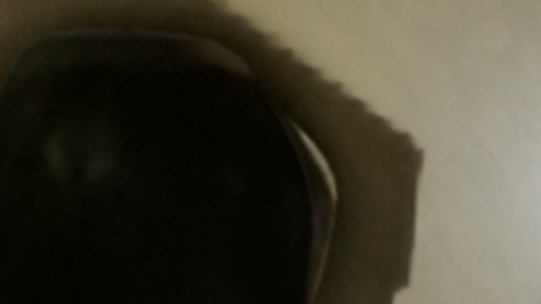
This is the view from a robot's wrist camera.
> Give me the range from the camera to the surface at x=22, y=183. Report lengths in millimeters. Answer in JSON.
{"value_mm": 93}
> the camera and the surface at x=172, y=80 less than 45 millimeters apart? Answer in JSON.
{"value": false}
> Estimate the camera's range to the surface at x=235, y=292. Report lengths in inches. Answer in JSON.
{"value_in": 3.7}
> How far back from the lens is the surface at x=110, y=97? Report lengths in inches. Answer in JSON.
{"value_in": 3.8}
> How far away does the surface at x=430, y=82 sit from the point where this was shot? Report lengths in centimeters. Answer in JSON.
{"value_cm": 11.4}
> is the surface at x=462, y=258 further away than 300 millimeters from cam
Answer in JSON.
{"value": false}
